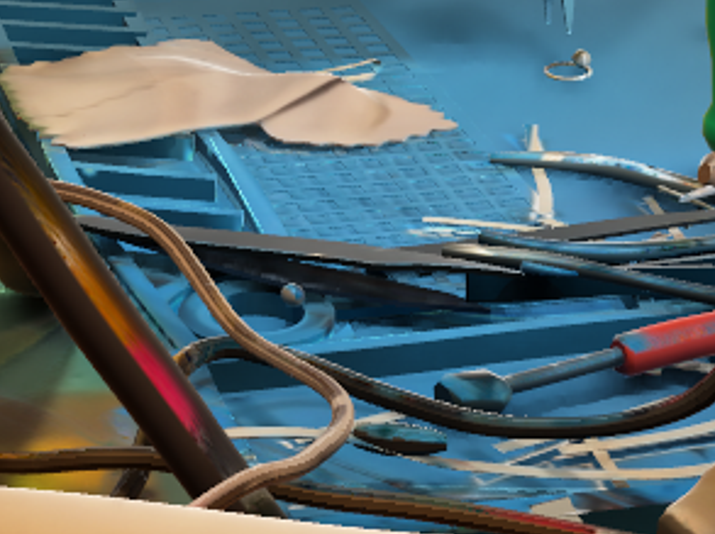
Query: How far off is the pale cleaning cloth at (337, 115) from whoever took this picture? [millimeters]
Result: 870 millimetres
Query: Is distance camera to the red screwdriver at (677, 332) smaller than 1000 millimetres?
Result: yes
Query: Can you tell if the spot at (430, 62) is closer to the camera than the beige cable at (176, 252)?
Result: no
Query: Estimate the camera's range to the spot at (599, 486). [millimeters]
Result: 691 millimetres
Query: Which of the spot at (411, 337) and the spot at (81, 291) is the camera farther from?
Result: the spot at (411, 337)
